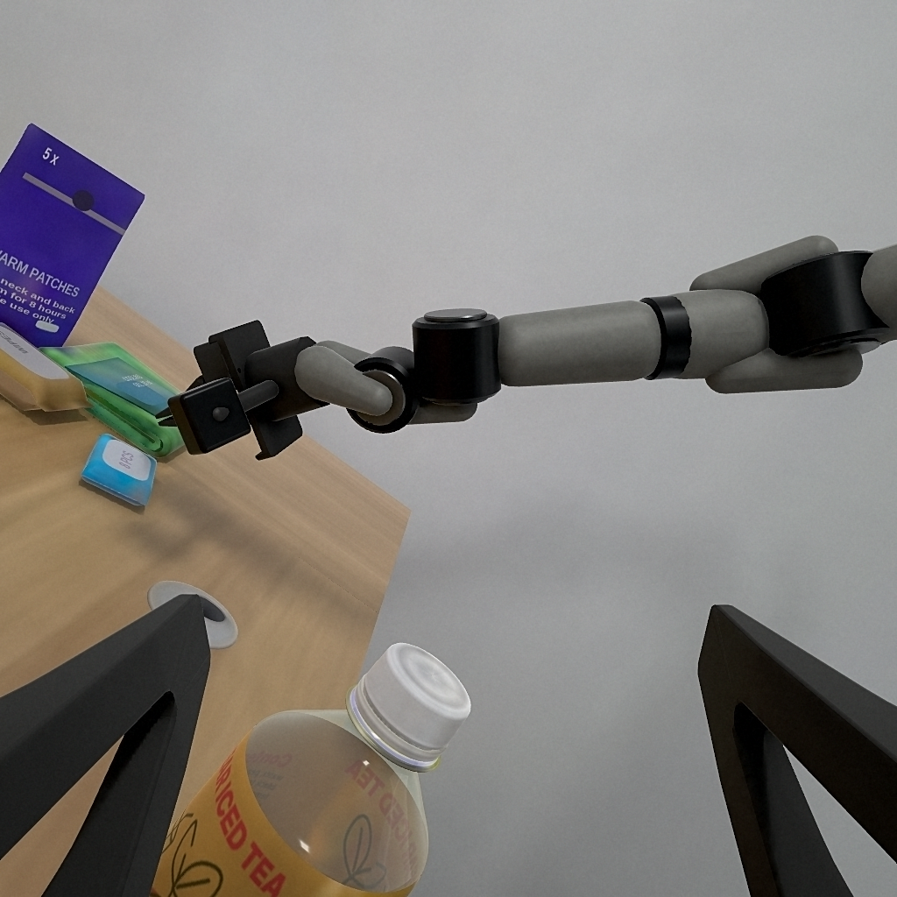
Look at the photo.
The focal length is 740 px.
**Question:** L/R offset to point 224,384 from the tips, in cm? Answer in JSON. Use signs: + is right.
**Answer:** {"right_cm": -15.8}

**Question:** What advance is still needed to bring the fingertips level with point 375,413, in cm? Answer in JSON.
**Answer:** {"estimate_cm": 39.1}

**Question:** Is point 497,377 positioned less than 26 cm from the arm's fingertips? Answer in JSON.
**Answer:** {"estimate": false}

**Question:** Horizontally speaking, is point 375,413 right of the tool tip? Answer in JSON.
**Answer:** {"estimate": false}

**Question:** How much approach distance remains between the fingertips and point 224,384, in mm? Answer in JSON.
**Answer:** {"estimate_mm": 374}

